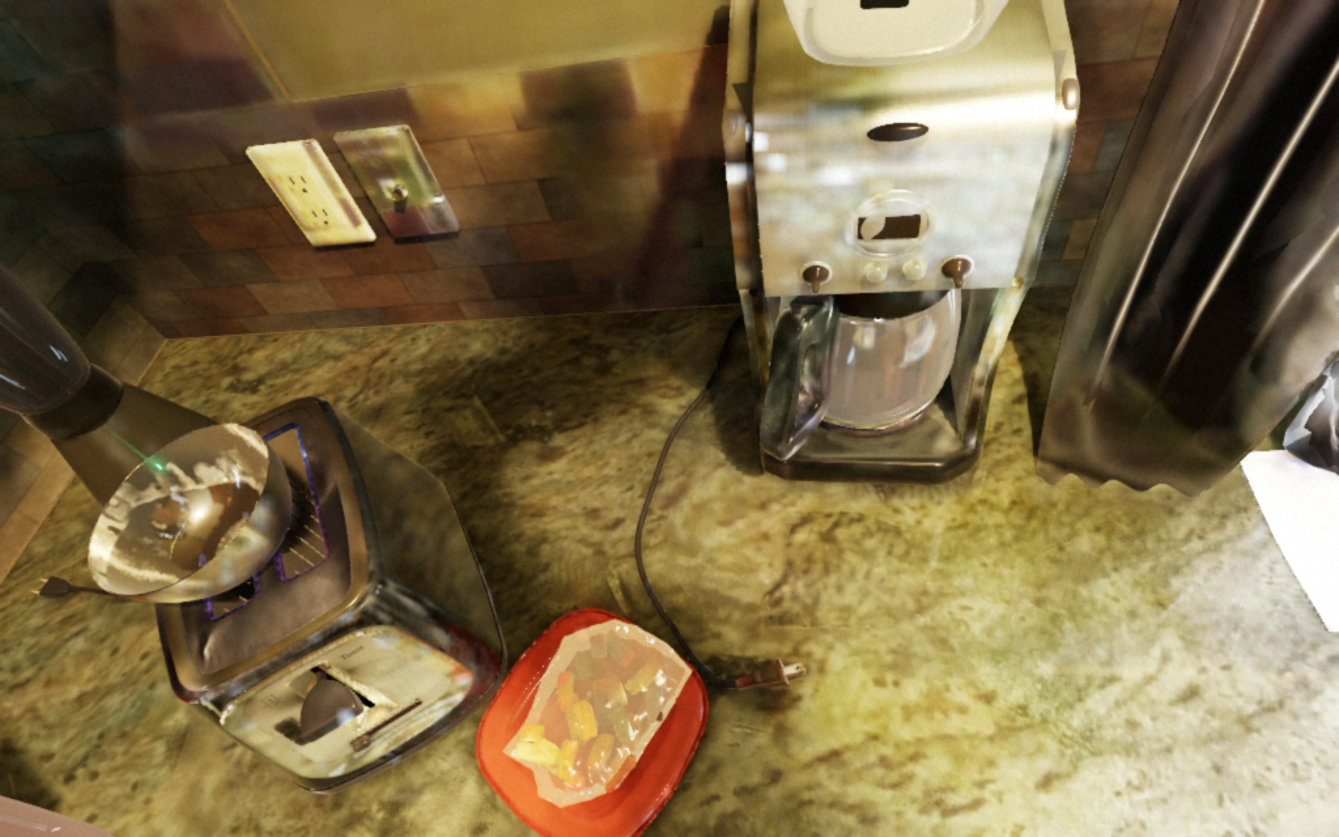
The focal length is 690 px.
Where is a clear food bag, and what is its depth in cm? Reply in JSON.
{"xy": [604, 700], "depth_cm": 52.3}
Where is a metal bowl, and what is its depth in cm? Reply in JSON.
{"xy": [183, 480], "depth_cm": 47.9}
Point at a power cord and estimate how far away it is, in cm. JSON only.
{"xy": [779, 671], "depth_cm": 51.7}
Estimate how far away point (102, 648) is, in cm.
66.0
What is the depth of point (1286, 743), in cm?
45.8
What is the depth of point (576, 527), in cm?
64.9
